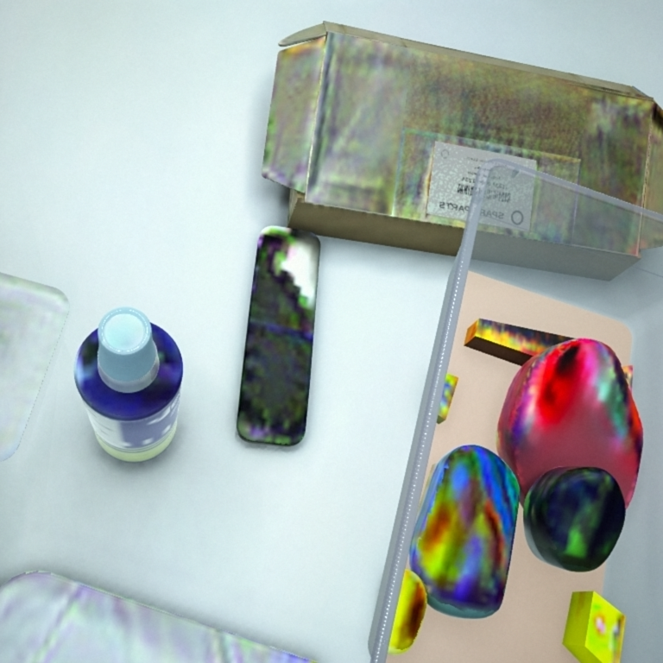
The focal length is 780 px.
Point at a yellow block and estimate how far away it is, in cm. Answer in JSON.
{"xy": [589, 626], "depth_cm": 49.0}
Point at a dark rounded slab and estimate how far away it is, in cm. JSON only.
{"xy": [280, 342], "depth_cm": 53.4}
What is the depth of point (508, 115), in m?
0.554
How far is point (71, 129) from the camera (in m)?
0.563
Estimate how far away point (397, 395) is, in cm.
54.8
